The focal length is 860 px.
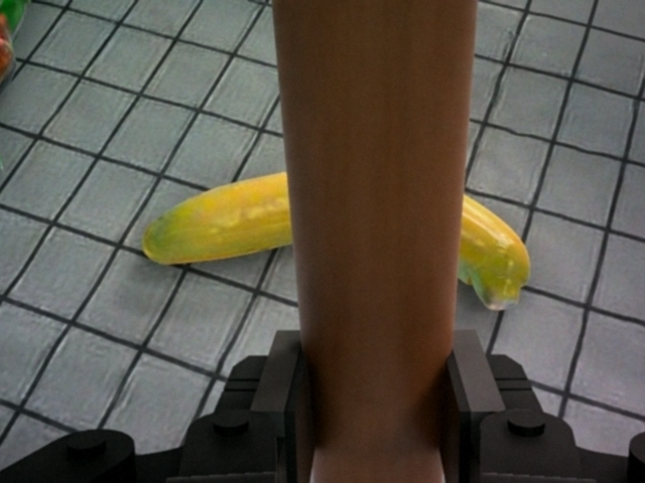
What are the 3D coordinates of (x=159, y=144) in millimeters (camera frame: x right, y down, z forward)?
(-89, -53, 469)

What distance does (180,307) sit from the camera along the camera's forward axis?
416mm

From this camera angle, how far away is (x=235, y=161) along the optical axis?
1.519 ft

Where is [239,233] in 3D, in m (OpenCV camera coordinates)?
(-0.040, -0.004, 0.411)

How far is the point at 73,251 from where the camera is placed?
43.3 cm

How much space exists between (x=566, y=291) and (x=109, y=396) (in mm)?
222

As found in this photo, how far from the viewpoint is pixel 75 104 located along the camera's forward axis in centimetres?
48.7

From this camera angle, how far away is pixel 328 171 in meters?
0.112

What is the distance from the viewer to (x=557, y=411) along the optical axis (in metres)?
0.383

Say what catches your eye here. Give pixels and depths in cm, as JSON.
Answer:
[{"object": "yellow banana", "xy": [257, 213], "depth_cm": 41.2}]

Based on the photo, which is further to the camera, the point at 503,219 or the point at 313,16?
the point at 503,219

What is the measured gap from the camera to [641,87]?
1.595 feet

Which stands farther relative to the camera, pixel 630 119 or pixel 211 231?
pixel 630 119

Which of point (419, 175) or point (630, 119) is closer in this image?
point (419, 175)

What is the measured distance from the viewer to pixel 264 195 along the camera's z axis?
0.416 meters

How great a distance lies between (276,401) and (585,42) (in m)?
0.435

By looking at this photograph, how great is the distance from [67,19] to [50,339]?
21.9 cm

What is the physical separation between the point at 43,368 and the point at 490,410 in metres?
0.317
